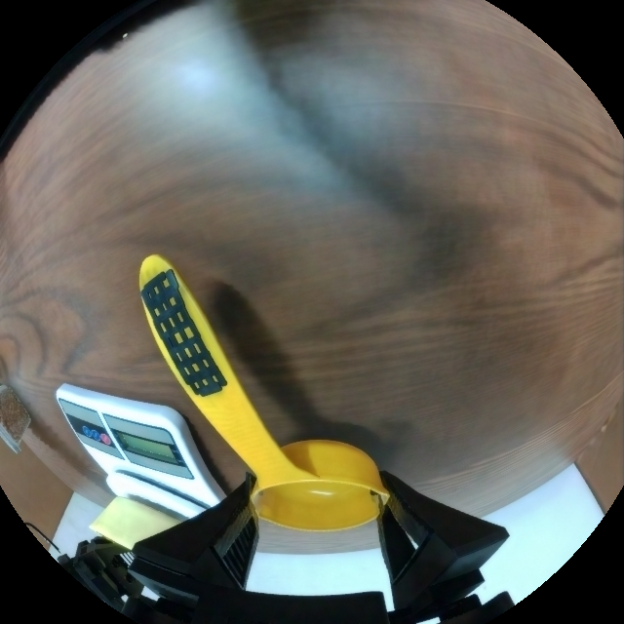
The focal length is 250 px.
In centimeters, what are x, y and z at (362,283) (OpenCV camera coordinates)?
(2.1, -1.2, 9.9)

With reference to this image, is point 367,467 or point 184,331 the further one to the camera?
point 367,467

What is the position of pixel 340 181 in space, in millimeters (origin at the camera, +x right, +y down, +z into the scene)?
(11, -49, 83)

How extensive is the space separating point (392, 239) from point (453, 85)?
0.080 metres

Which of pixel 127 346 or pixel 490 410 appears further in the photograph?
pixel 490 410

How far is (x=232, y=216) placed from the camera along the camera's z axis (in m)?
0.088

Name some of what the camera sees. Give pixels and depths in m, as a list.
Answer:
- yellow scoop (332, 492): 0.120 m

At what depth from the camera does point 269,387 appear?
123 mm

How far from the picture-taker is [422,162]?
0.255ft

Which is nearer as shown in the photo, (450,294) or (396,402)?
(450,294)

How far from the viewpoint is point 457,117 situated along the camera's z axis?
0.067m

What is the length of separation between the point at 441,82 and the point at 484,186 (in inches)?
1.98

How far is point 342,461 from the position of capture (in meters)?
0.088

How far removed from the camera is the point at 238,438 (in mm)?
74

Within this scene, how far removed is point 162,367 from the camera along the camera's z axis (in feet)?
0.394

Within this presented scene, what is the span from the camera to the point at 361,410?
130mm

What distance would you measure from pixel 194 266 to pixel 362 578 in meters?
0.582

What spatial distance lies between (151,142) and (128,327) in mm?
95
